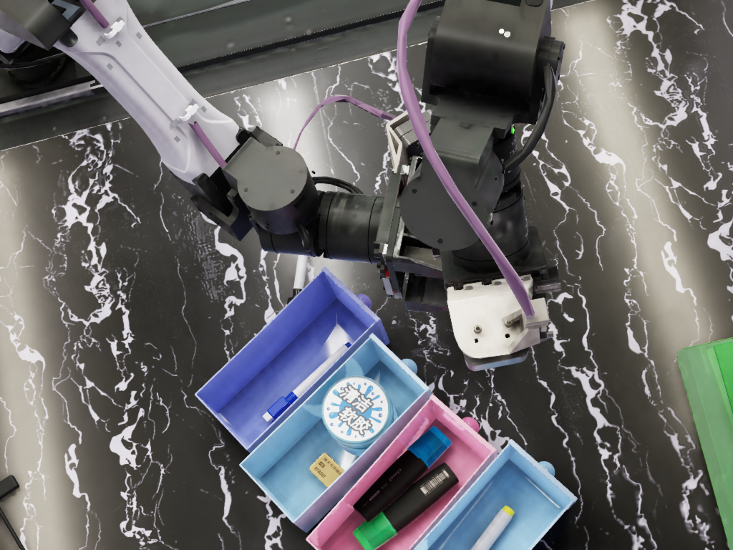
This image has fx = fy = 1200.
Operator: Range to the white marker @ x=482, y=544? Tell me briefly.
Robot: I'd say 108.1 cm.
Operator: I'd like the distance from the camera to the black marker @ x=426, y=498. Tell me briefly.
Robot: Somewhere near 109.7 cm.
Operator: Could you tell me how far apart the black highlighter @ x=386, y=490 and the white marker @ x=482, y=544 really are? Tell me briefly.
Robot: 9.9 cm
Operator: Could you estimate how far the spot at x=84, y=72 is from the camera? Tell me briefly.
Robot: Its depth is about 129.4 cm.
Operator: I need to know: is the spot at x=34, y=516 over 200 cm from the camera? True or false?
Robot: False
Operator: how far away is the spot at x=84, y=72 from the spot at x=34, y=516
Tell me briefly.
Robot: Around 47.0 cm, point to point.
Operator: Say how far the black marker @ x=426, y=498 is from the spot at x=66, y=264. Tell me briefly.
Robot: My estimate is 44.4 cm.
Operator: Estimate the camera's range to the black highlighter @ x=386, y=490. Tell me briefly.
Robot: Approximately 109.8 cm.
